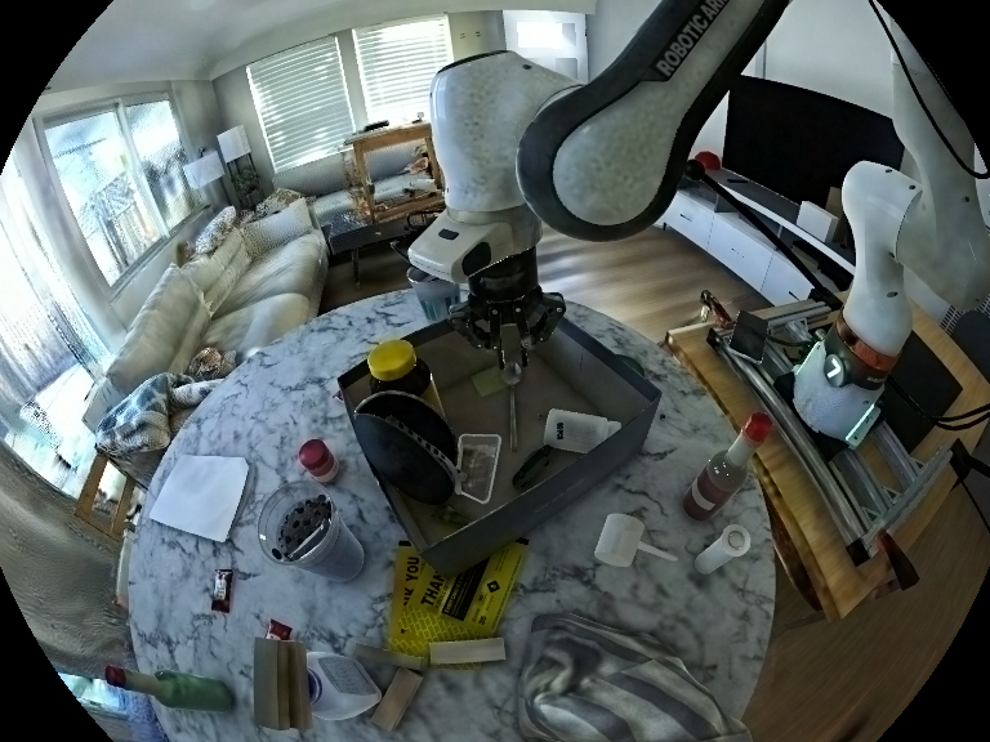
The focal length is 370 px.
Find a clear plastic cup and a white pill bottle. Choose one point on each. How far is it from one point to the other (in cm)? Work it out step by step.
Clear plastic cup: pixel (330, 541), depth: about 30.7 cm
White pill bottle: pixel (585, 434), depth: about 43.9 cm
Gap across the image: about 28.7 cm
Depth gap = 43.9 - 30.7 = 13.2 cm
Straight-line distance = sqrt(gap across the image^2 + depth gap^2) = sqrt(28.7^2 + 13.2^2) = 31.6 cm
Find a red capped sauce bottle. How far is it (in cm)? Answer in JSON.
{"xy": [721, 488], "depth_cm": 31.9}
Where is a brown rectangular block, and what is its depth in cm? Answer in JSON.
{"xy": [267, 675], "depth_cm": 16.5}
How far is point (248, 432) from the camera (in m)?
0.550
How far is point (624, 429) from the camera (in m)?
0.361
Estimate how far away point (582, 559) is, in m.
0.372
